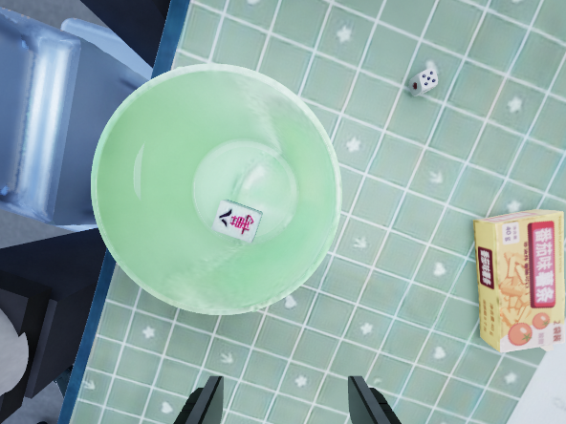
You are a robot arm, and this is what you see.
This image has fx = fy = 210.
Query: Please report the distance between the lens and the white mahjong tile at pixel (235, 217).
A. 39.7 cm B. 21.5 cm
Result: B.
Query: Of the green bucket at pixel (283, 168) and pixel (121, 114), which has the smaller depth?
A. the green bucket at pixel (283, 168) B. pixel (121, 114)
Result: B.
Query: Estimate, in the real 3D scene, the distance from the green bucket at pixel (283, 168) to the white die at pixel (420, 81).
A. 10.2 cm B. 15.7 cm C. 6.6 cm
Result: B.
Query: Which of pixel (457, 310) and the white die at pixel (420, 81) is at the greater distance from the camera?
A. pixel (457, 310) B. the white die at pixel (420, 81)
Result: A.
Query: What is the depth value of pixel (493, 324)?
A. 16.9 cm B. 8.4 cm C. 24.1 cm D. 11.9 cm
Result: C.
